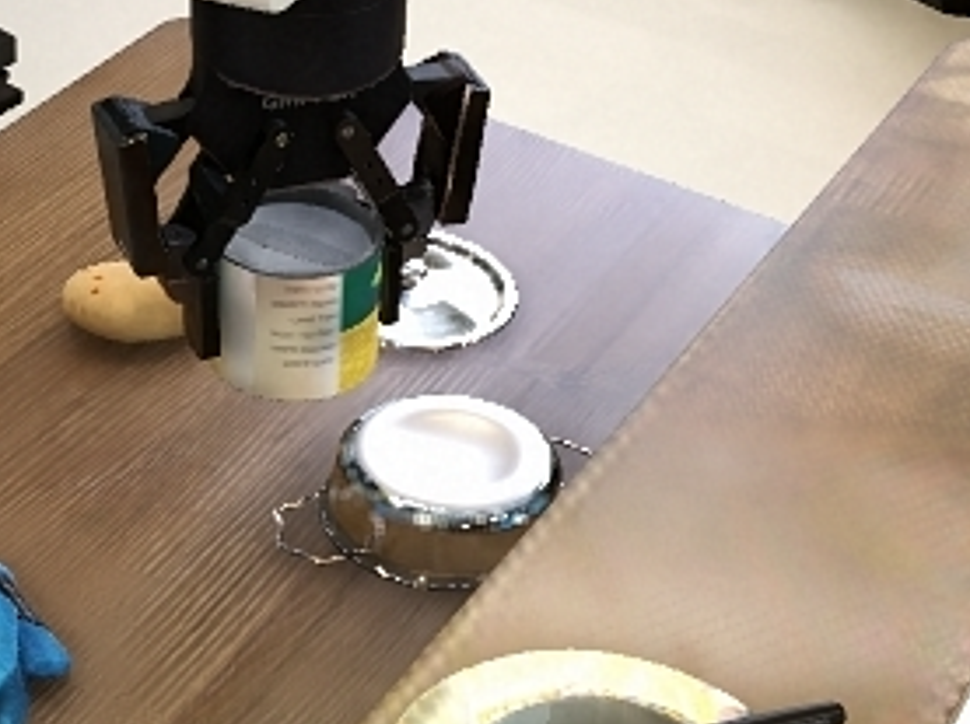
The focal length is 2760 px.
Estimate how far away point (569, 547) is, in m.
0.889
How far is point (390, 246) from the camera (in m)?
1.041
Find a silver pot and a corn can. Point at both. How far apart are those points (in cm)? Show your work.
Silver pot: at (446, 487), depth ≈ 106.3 cm
Corn can: at (337, 313), depth ≈ 101.8 cm
Difference across the image ≈ 7.3 cm
Depth difference = 106.3 − 101.8 = 4.5 cm
Straight-line distance = √(difference across the image² + depth difference²) = √(7.3² + 4.5²) = 8.6 cm
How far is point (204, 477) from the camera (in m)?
1.091
